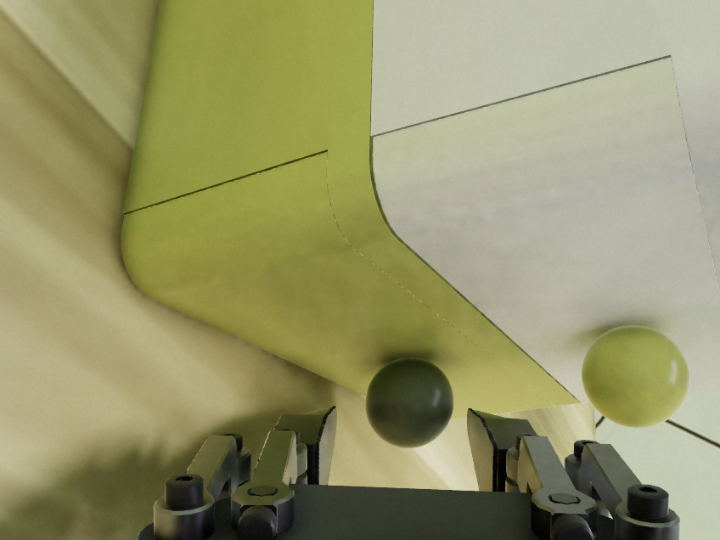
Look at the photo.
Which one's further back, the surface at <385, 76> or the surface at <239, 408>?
the surface at <239, 408>
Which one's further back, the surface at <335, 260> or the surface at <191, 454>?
the surface at <191, 454>
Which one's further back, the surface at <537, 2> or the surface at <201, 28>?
the surface at <201, 28>
